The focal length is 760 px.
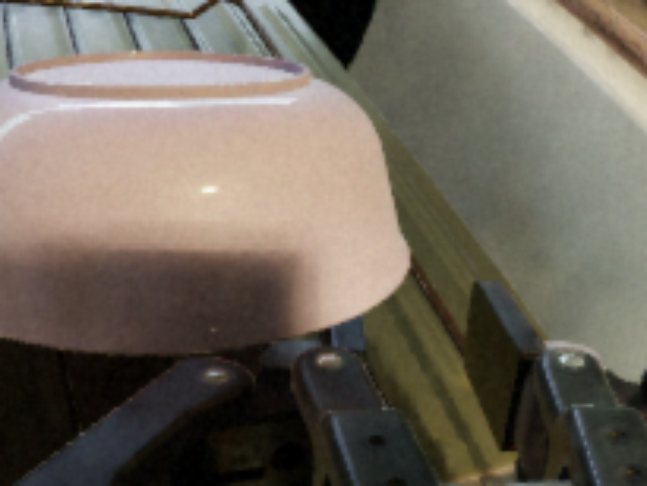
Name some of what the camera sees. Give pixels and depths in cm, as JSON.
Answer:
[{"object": "pink bowl", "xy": [197, 209], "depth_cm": 12.5}]

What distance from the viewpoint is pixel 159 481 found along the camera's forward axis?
99mm

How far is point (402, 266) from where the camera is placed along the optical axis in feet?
0.537

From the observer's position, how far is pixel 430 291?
21.7 cm

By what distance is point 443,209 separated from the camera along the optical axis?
291mm

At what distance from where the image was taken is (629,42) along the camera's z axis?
0.367 m

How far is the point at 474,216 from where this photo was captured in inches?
16.59

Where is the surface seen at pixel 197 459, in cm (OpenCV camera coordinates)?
(-2.0, 3.4, 11.6)

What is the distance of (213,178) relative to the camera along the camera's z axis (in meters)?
0.126

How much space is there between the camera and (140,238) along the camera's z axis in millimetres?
123

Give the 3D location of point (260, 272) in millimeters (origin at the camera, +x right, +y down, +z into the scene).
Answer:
(-11, 5, 130)
